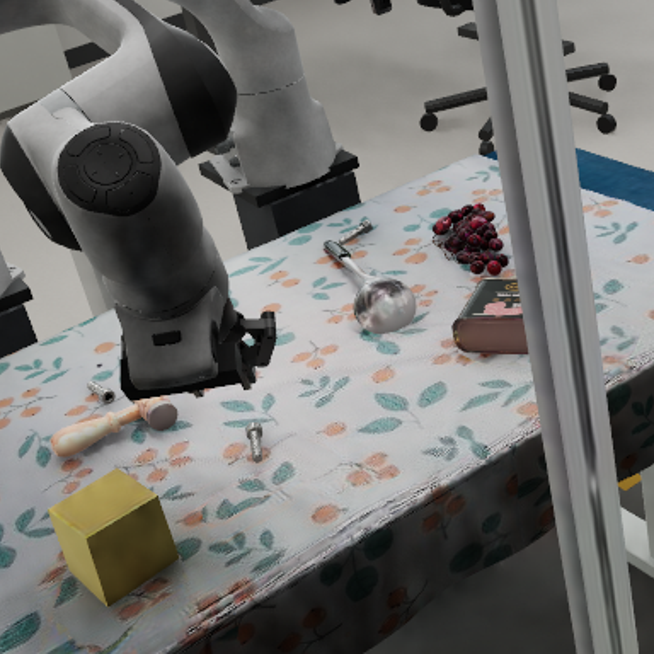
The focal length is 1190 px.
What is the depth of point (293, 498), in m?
1.072
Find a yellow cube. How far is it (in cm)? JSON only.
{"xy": [103, 528], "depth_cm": 96.8}
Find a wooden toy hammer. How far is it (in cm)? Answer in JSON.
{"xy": [77, 435], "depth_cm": 118.6}
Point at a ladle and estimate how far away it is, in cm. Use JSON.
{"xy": [392, 309], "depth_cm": 130.7}
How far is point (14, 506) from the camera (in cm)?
113.5
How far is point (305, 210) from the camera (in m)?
1.727
